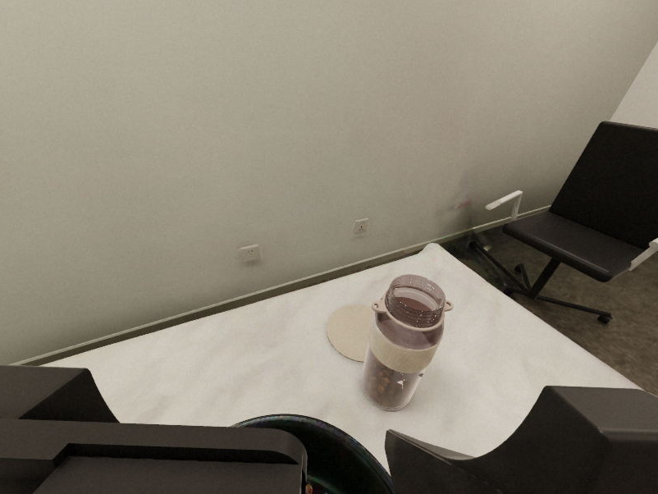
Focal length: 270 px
[request] So how far away from us is the clear bottle seen at (402, 343) in this picture (inches)?
[reply] 11.3 in, roughly.
[request] The office chair seen at (632, 176) — depth (inches)?
[reply] I'd estimate 48.5 in.
[request] distance camera point (63, 149)
Use inches.
[reply] 31.5 in.
[request] What depth would a depth sensor at the camera report for point (28, 203) (inches)?
[reply] It's roughly 32.4 in from the lens.
